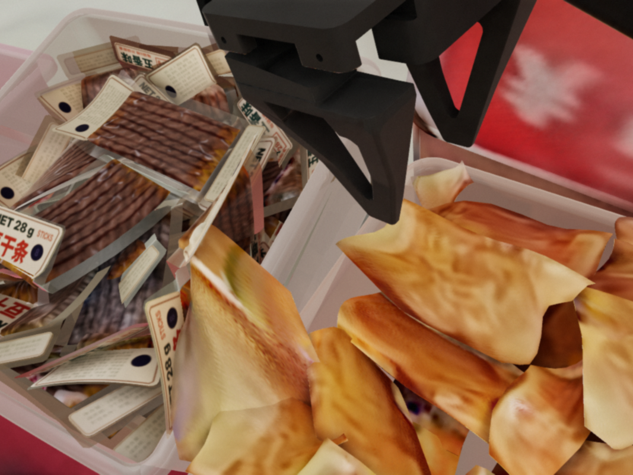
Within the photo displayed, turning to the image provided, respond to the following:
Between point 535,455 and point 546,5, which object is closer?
point 535,455

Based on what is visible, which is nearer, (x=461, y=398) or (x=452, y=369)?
(x=461, y=398)

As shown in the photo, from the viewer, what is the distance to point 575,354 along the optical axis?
0.32 metres

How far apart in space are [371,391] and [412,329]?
0.04 meters

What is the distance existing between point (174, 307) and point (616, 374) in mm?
202

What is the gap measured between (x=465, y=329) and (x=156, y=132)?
25.0 cm

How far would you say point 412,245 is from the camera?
320 mm

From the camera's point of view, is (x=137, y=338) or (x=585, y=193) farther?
(x=585, y=193)

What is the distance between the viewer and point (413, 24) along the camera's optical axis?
169 mm

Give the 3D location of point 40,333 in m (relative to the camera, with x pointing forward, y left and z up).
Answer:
(0.313, 0.150, -0.052)

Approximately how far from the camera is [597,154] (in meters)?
0.33

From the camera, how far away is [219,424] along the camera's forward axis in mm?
267

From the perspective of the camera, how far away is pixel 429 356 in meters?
0.29

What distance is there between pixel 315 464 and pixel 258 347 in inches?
2.35

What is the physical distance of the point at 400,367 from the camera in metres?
0.28

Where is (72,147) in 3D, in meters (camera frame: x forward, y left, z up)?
(0.445, 0.188, 0.069)

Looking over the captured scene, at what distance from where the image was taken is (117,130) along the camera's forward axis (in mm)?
422

